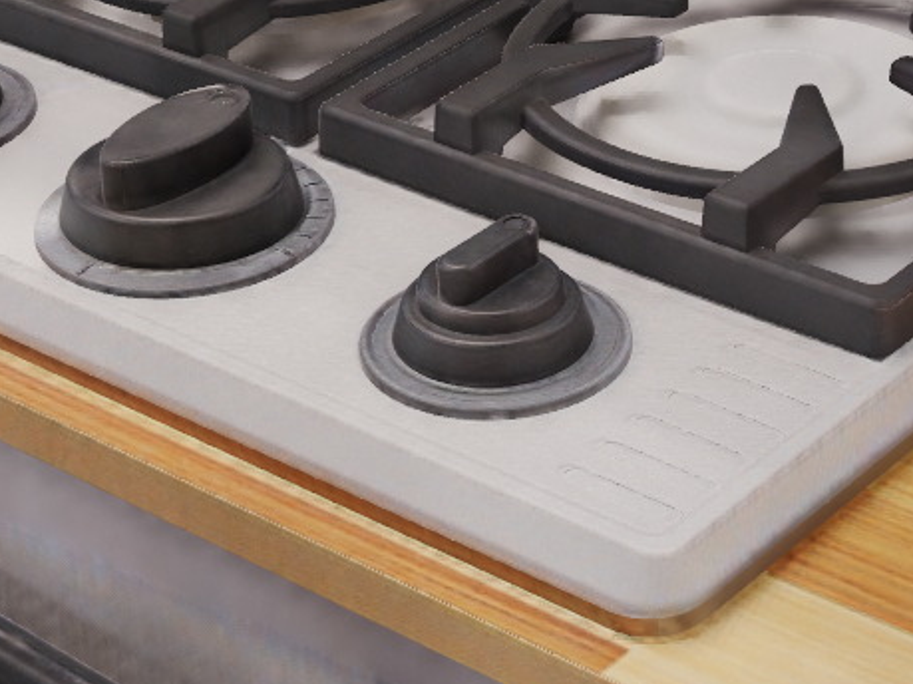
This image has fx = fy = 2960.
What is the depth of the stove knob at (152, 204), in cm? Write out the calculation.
Physical size: about 4.6 cm
Edge pixels: (73, 244), (277, 143)
Apparent size = sqrt((277 - 73)^2 + (244 - 143)^2) = 228 px
Distance from the camera = focal length * physical size / apparent size = 2960 * 4.6 / 228 = 59.7 cm
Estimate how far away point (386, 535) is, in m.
0.510
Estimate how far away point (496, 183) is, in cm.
56.9
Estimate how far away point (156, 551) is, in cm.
58.2
